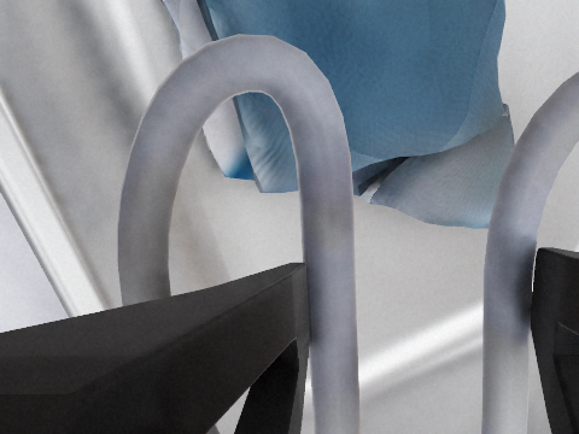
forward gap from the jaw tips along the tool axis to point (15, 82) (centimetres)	5.3
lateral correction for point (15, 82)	left
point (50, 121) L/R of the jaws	left
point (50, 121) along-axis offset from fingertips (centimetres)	6.5
